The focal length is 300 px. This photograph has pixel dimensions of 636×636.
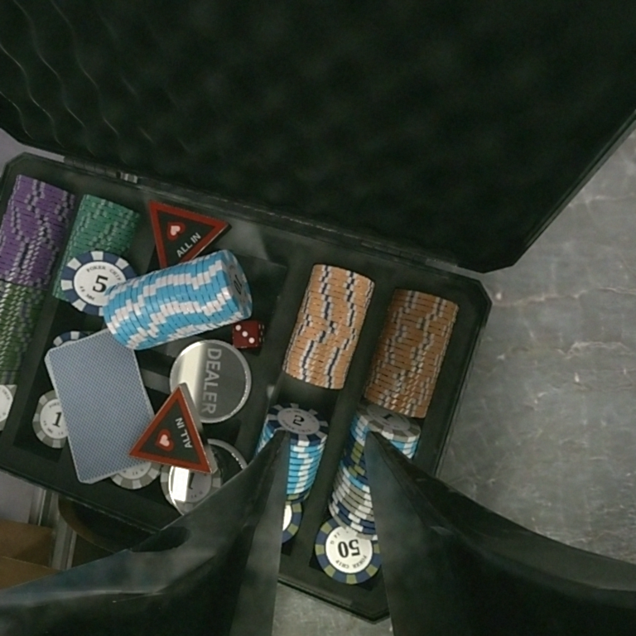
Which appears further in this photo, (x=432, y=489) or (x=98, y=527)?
(x=98, y=527)

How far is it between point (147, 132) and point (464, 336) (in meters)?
0.215

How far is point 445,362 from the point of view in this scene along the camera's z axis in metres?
0.174

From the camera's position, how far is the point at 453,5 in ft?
0.323

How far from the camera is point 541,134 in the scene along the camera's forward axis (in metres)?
0.120

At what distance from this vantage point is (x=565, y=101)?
10.8 cm

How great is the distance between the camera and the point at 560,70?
0.106m

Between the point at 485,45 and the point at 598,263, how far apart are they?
0.190 meters

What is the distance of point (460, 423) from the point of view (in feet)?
0.727

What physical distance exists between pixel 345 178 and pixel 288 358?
104 millimetres

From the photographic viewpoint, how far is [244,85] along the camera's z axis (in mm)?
140

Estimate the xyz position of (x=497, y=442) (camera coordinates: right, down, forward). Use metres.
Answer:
(0.131, 0.091, 0.219)

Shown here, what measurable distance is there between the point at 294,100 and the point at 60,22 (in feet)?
0.400

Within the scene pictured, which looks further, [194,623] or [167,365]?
[167,365]

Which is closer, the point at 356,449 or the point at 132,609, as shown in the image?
the point at 132,609

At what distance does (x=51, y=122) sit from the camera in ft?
0.625

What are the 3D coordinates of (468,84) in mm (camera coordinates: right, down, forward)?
(57, -89, 114)
